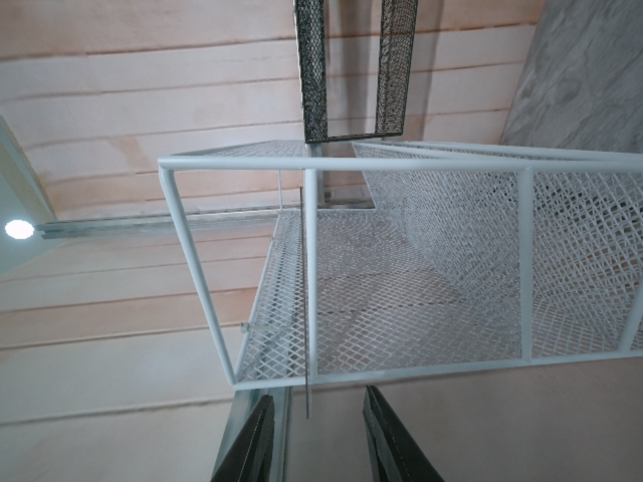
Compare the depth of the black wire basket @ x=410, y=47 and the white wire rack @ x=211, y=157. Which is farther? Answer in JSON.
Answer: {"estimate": "black wire basket"}
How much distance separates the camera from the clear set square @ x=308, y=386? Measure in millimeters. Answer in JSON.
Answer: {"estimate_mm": 101}
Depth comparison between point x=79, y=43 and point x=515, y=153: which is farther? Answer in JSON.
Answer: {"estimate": "point x=79, y=43"}
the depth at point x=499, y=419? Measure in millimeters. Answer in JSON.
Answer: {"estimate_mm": 129}
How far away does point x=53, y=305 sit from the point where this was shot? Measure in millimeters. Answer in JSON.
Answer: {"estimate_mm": 253}
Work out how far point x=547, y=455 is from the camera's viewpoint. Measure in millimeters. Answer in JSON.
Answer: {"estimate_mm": 114}
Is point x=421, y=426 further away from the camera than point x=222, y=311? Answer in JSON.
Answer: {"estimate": false}
